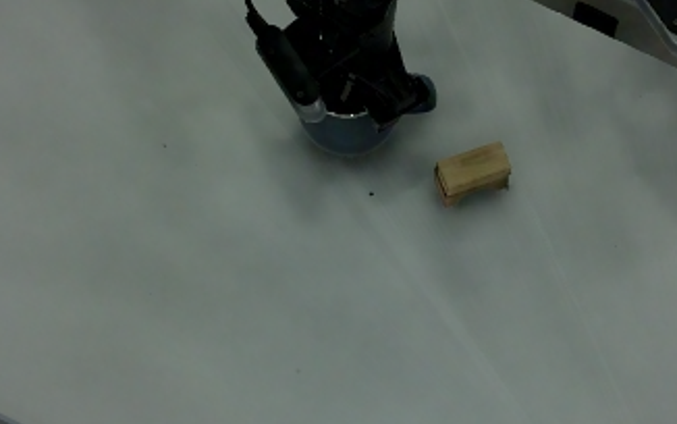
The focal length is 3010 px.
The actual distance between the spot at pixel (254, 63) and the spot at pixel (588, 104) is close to 1 foot.
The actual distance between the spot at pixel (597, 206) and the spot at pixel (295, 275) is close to 1 foot.
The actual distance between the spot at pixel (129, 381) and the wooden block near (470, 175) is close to 1 foot.
